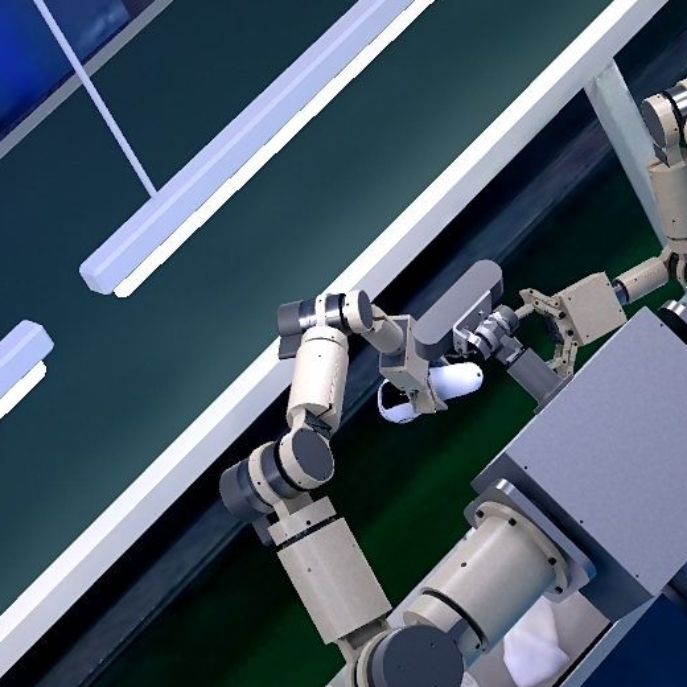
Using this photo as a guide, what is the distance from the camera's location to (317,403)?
12.140 feet

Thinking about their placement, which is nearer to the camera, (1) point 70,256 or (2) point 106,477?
(2) point 106,477

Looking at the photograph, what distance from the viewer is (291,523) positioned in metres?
3.67

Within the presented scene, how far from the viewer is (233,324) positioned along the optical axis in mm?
4085

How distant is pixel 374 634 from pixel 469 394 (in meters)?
0.98

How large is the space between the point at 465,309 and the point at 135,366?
0.57 meters

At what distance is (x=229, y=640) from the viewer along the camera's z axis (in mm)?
4423

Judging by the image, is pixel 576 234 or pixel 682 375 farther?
pixel 576 234

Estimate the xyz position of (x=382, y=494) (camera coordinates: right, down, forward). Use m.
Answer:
(0.061, 0.238, 4.529)

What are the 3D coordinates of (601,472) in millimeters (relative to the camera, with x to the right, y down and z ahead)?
(330, 164, 3668)

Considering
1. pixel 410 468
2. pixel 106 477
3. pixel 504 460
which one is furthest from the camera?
pixel 410 468

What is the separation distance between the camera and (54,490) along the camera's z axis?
3.97 meters

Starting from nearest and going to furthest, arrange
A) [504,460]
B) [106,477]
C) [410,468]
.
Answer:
[504,460] → [106,477] → [410,468]

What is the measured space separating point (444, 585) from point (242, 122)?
63.6 centimetres

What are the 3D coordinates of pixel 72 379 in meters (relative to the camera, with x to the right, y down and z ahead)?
(-0.392, 0.052, 4.155)

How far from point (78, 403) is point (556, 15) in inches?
36.94

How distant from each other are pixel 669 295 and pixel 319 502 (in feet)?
3.63

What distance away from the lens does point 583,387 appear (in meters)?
3.70

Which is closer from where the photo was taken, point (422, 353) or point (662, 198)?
point (422, 353)

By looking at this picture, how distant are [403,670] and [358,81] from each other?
1.20m

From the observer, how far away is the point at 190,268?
4241 millimetres

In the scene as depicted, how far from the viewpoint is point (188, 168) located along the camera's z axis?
3552 millimetres

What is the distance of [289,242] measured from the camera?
4.18m
